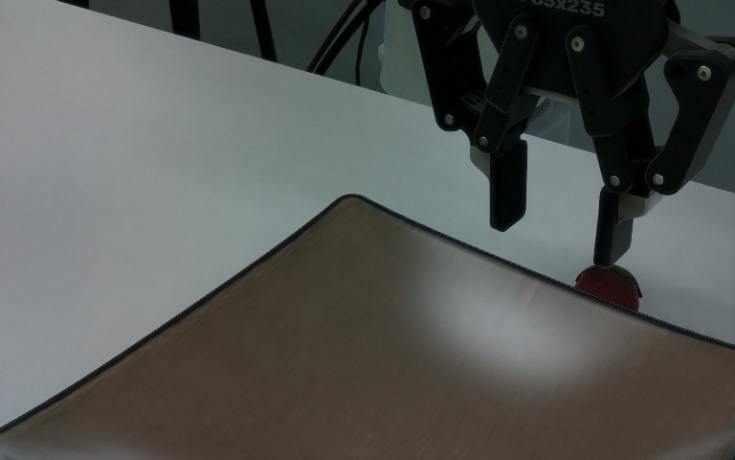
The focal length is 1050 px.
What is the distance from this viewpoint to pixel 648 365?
0.401 meters

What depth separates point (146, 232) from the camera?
0.583 meters

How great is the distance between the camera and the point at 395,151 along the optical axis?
0.653 m

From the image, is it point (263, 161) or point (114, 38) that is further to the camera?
point (114, 38)

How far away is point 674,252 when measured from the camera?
554 mm

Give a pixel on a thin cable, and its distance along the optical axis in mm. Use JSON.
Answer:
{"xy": [334, 32], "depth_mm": 1112}

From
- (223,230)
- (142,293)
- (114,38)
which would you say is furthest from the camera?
(114,38)

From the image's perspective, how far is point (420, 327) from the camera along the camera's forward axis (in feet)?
1.460

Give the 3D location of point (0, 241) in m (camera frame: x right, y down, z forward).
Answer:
(-0.203, 0.006, 0.579)

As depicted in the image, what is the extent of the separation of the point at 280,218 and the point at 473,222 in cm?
10.8

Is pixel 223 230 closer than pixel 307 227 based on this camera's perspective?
No

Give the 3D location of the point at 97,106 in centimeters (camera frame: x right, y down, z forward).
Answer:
(-18.4, -8.4, 71.6)

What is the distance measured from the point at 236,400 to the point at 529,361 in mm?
118

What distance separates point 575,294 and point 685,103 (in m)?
0.092

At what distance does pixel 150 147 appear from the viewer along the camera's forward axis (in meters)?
0.666

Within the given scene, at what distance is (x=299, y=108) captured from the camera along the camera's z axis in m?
0.706

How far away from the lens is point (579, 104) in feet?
1.345

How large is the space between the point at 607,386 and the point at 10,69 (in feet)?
1.775
